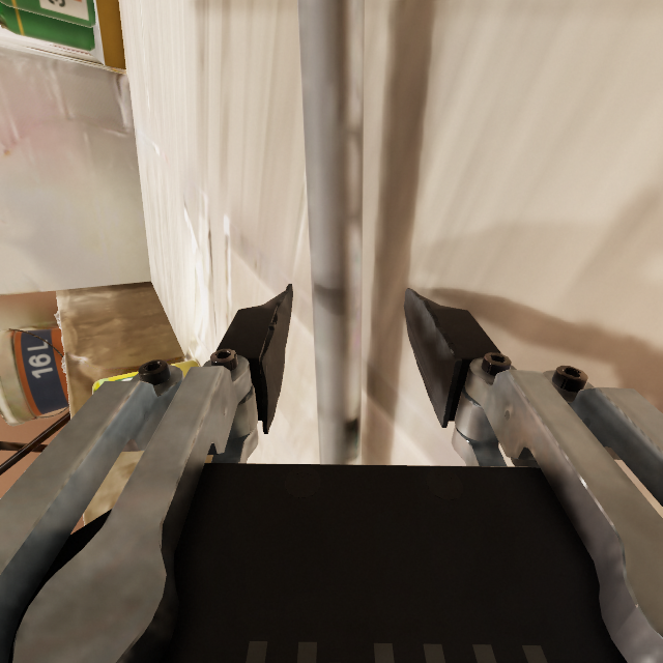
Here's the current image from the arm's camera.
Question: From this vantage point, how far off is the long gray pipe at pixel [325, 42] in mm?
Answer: 105 mm

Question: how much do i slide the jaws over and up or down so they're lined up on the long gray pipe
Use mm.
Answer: left 8 mm, then up 80 mm

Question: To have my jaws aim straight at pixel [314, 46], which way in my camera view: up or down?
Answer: up

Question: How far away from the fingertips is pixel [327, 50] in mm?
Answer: 79 mm

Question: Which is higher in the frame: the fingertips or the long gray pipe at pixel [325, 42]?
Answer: the long gray pipe at pixel [325, 42]

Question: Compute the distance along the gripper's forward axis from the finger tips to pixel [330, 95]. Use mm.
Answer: 8 mm

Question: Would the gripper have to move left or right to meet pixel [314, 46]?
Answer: left

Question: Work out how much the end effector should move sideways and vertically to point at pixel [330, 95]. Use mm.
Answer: left 6 mm, then up 66 mm

